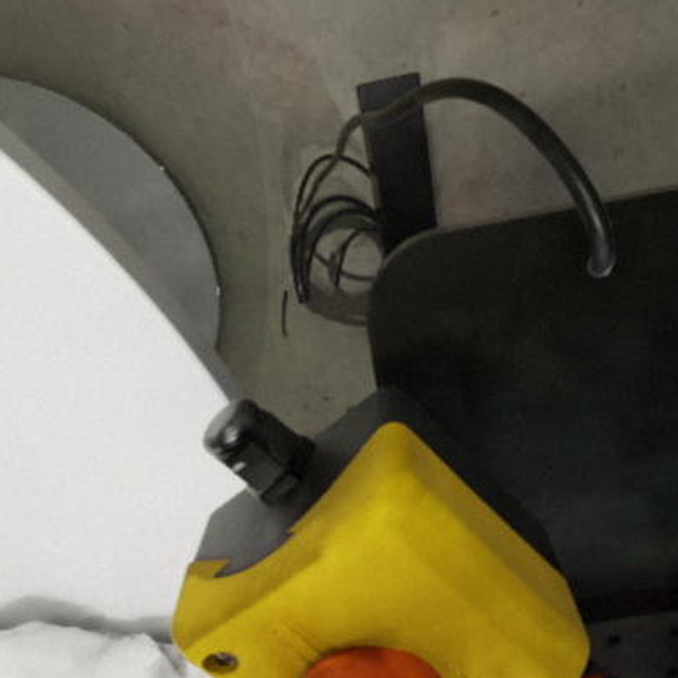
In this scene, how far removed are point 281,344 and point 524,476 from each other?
0.847 metres

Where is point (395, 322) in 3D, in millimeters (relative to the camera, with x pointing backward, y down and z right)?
(-213, -4, 18)

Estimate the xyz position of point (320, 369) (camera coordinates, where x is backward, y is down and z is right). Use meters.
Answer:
(-1.089, 0.056, -0.030)

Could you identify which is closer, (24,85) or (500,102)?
(500,102)

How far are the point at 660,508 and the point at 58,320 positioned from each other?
0.255 m

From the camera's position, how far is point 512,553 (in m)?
0.156

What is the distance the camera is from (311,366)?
1086mm

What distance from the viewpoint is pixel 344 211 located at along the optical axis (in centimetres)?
98.1

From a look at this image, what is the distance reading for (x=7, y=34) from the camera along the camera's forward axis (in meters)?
0.891

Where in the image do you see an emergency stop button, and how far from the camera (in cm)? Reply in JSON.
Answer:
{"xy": [391, 542], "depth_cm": 13.0}

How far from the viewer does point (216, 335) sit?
1.053m

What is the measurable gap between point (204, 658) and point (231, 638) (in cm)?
1.2

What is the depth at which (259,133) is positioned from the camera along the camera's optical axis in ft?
3.102

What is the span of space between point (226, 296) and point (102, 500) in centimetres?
72.3

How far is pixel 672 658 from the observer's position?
261 mm

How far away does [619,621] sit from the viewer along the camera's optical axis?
251mm
